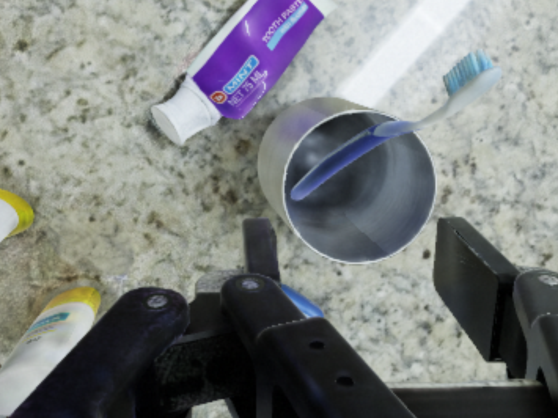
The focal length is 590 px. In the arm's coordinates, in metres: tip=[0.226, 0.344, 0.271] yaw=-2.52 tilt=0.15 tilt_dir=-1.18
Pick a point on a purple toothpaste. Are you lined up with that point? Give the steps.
Purple toothpaste: at (233, 90)
Going straight down, the gripper lands at: (267, 152)
Gap right in the image ≈ -0.022 m
Gap up in the image ≈ 0.041 m
Image right, in the arm's axes = (cos(yaw), sin(yaw)) = (cos(-2.52), sin(-2.52)) = (-0.813, -0.582)
Image up, in the arm's axes = (-sin(yaw), cos(yaw)) = (0.582, -0.813)
Move = gap right × image right + gap up × image up = -0.022 × (-0.813, -0.582) + 0.041 × (0.582, -0.813) = (0.042, -0.021) m
New position = tip + move = (0.226, 0.344) + (0.042, -0.021) = (0.268, 0.323) m
Distance to move = √(0.042² + (-0.021)²) = 0.047 m
Lined up (within 0.02 m)? 0.047 ≥ 0.02, so no
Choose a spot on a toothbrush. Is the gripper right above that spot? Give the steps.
Toothbrush: at (478, 66)
Going straight down, the gripper lands at: (267, 152)
Gap right in the image ≈ 0.065 m
Gap up in the image ≈ 0.052 m
Image right, in the arm's axes = (cos(yaw), sin(yaw)) = (cos(-2.52), sin(-2.52)) = (-0.813, -0.582)
Image up, in the arm's axes = (-sin(yaw), cos(yaw)) = (0.582, -0.813)
Move = gap right × image right + gap up × image up = 0.065 × (-0.813, -0.582) + 0.052 × (0.582, -0.813) = (-0.023, -0.080) m
New position = tip + move = (0.226, 0.344) + (-0.023, -0.080) = (0.203, 0.264) m
Distance to move = √((-0.023)² + (-0.080)²) = 0.083 m
Lined up (within 0.02 m)? 0.083 ≥ 0.02, so no
